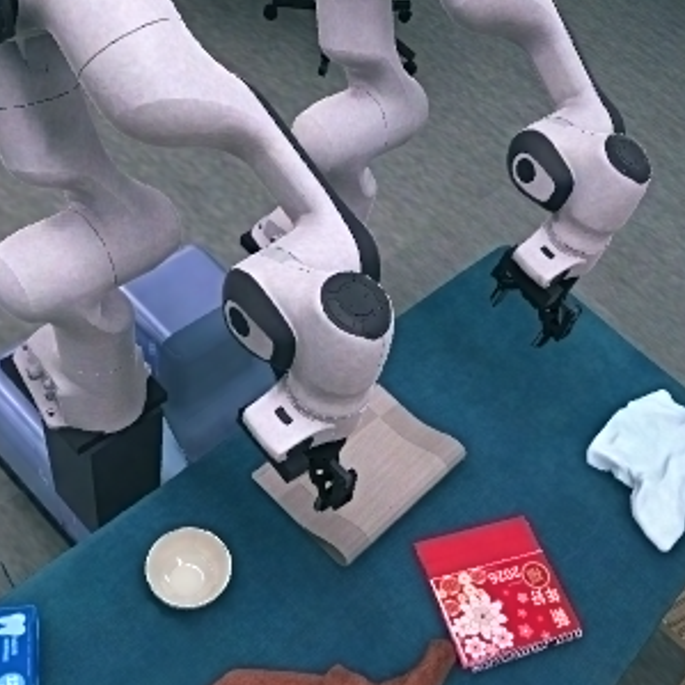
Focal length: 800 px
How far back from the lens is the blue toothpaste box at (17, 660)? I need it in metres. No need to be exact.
1.0

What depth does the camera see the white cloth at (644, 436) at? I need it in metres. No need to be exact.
1.5

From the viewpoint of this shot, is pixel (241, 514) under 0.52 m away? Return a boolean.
False

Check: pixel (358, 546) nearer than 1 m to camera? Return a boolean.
False

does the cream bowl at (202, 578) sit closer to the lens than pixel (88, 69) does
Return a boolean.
False

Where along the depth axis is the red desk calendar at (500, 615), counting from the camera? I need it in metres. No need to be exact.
1.2

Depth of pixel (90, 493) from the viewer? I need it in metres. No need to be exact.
1.4

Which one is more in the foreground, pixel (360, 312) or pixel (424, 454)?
pixel (360, 312)

